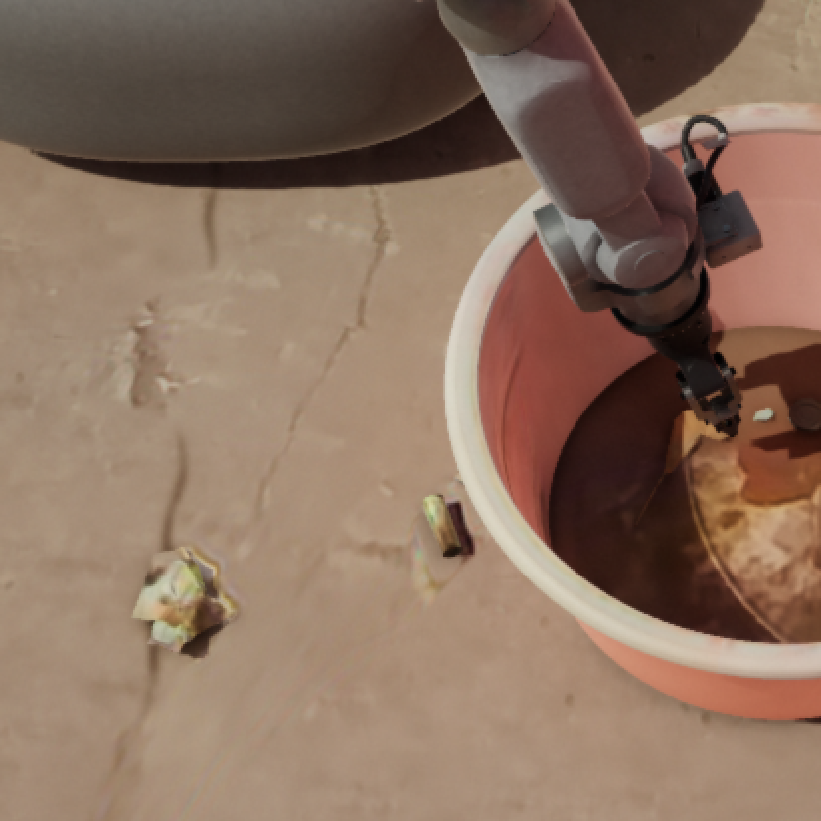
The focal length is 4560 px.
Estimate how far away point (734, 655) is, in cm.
306.9
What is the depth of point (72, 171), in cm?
351.1
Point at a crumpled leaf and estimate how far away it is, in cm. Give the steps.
Position in the image: (185, 611)
Opposite edges: (139, 620), (202, 579)
Span in the image = √((202 − 139)² + (620 − 579)²) = 75 px
True span ≈ 5.5 cm
Distance = focal length × true span ÷ span in the image = 4560 × 5.5 ÷ 75 = 334.4 cm
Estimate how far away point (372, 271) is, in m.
3.461
